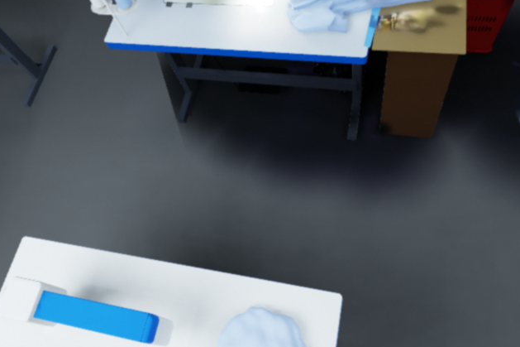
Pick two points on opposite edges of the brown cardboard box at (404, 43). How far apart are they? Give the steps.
Physical size ≈ 34.5 cm
Edge pixels: (366, 36), (461, 54)
Size in the image = √((461 - 366)² + (54 - 36)²) = 97 px
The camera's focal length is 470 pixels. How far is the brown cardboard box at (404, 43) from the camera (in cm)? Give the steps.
Depth = focal length × physical size / size in the image = 470 × 34.5 / 97 = 167.2 cm
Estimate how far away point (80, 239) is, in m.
2.453
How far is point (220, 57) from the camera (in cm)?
281.0
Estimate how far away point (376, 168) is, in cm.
233.3
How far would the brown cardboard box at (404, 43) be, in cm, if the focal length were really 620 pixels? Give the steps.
Depth = focal length × physical size / size in the image = 620 × 34.5 / 97 = 220.5 cm
